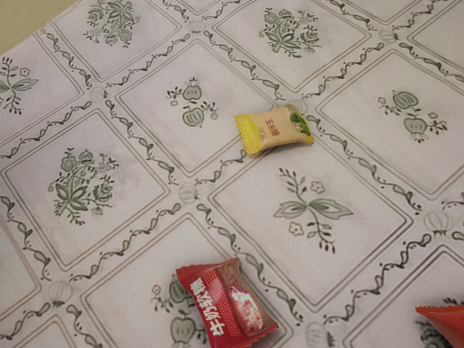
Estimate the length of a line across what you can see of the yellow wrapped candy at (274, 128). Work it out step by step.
Physical size ~ 4.1 cm
Edges: (241, 136), (306, 122)
Size in pixels = sqrt((306 - 241)**2 + (136 - 122)**2) = 66 px
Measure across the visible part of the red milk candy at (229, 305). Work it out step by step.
Physical size ~ 4.5 cm
Edges: (210, 263), (248, 346)
Size in pixels = sqrt((248 - 210)**2 + (346 - 263)**2) = 91 px
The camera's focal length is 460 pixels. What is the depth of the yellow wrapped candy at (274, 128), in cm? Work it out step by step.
Depth = focal length * physical size / size in pixels = 460 * 4.1 / 66 = 28.6 cm
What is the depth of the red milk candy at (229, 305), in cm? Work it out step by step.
Depth = focal length * physical size / size in pixels = 460 * 4.5 / 91 = 22.7 cm
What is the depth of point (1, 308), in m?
0.244
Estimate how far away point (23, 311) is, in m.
0.241
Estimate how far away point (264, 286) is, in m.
0.234
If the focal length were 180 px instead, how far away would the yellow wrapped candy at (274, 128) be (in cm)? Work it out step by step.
Depth = focal length * physical size / size in pixels = 180 * 4.1 / 66 = 11.2 cm
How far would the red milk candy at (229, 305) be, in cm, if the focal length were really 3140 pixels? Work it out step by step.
Depth = focal length * physical size / size in pixels = 3140 * 4.5 / 91 = 155.3 cm
